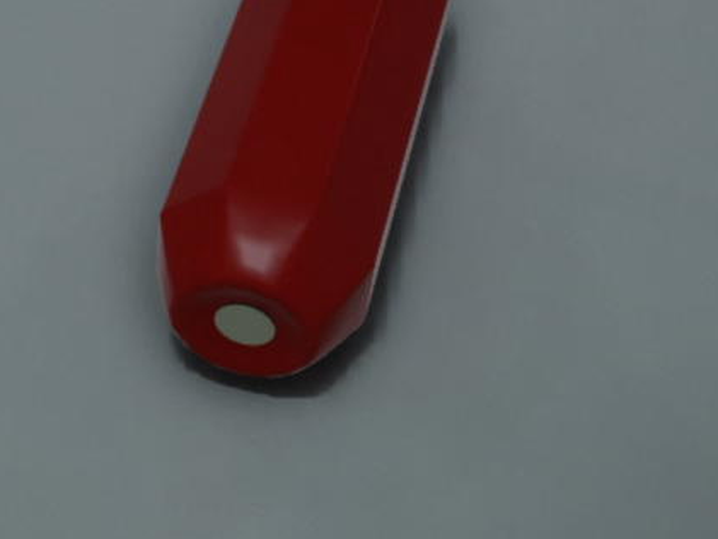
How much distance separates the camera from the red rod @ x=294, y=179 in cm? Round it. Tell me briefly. 17 cm, roughly.
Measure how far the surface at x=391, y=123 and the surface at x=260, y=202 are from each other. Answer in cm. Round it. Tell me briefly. Somewhere around 2 cm.
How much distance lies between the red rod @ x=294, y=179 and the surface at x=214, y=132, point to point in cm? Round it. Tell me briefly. They're about 1 cm apart.
